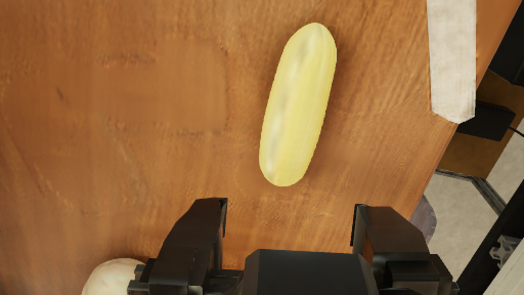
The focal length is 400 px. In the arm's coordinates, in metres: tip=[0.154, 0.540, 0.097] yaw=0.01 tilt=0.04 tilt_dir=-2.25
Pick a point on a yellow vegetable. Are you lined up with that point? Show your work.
Yellow vegetable: at (291, 149)
Going straight down, the gripper lands at: (285, 153)
Offset right in the picture ≈ 0.004 m
Offset up in the picture ≈ 0.003 m
Picture right, in the arm's axes = (cos(yaw), sin(yaw)) = (cos(0.01), sin(0.01)) = (1.000, 0.010)
Picture up, in the arm's axes = (-sin(yaw), cos(yaw)) = (-0.010, 1.000)
Move = offset right × picture right + offset up × picture up = 0.004 × (1.000, 0.010) + 0.003 × (-0.010, 1.000) = (0.004, 0.003) m
Target = tip + move = (0.154, 0.540) + (0.004, 0.003) = (0.158, 0.543) m
Distance to move = √(0.004² + 0.003²) = 0.005 m
Lined up (within 0.02 m)? 0.005 < 0.02, so yes
